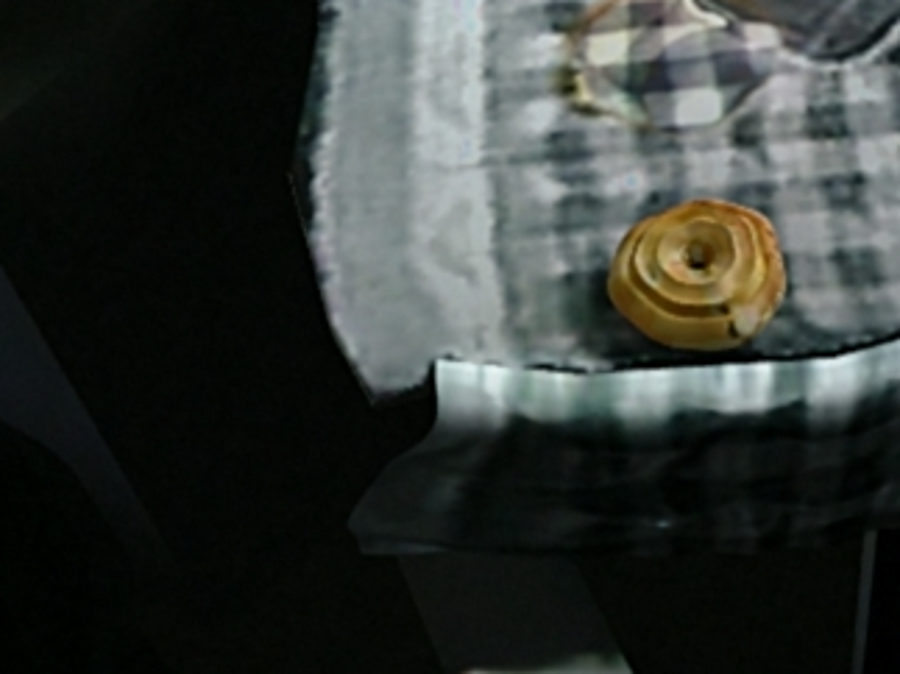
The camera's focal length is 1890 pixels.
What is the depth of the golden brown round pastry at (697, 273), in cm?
41.9
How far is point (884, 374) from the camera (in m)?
0.403
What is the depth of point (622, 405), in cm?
40.9
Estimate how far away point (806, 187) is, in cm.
43.1
